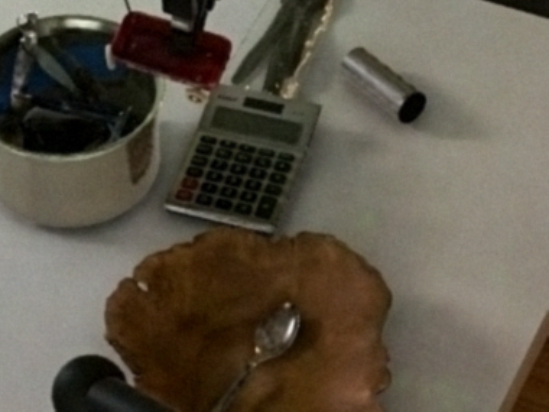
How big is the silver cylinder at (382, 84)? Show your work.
Physical size ≈ 8.7 cm
Edge pixels: (345, 56), (420, 114)
Apparent size = √((420 − 345)² + (114 − 56)²) = 95 px
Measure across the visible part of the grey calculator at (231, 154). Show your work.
Physical size ≈ 10.2 cm
Edge pixels: (192, 141), (297, 176)
Apparent size = √((297 − 192)² + (176 − 141)²) = 111 px
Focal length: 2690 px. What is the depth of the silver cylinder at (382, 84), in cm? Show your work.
Depth = focal length × physical size / apparent size = 2690 × 8.7 / 95 = 246.3 cm
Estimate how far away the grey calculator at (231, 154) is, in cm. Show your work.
Depth = focal length × physical size / apparent size = 2690 × 10.2 / 111 = 247.2 cm
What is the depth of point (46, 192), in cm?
230.7
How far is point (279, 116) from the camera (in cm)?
240.0
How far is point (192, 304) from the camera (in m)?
2.23
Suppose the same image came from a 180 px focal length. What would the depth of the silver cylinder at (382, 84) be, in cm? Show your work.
Depth = focal length × physical size / apparent size = 180 × 8.7 / 95 = 16.5 cm
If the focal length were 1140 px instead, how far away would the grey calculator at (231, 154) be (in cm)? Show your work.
Depth = focal length × physical size / apparent size = 1140 × 10.2 / 111 = 104.8 cm
